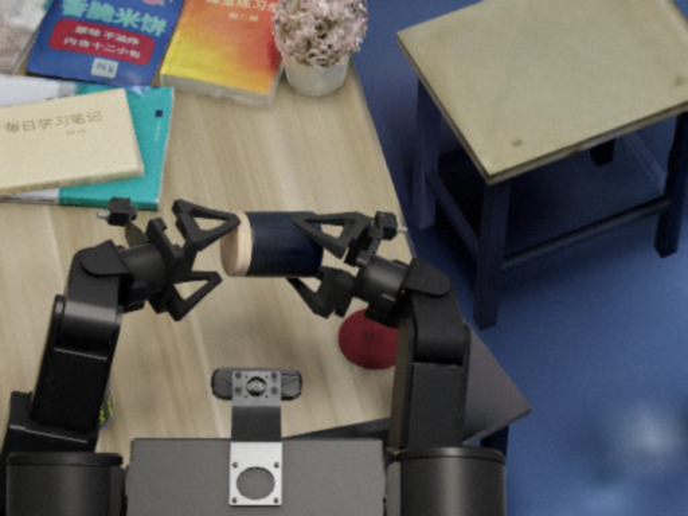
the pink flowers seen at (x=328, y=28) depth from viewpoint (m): 3.61
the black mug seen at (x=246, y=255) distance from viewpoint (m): 3.23
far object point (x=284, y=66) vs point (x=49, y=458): point (x=284, y=66)
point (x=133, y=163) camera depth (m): 3.61
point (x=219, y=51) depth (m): 3.73
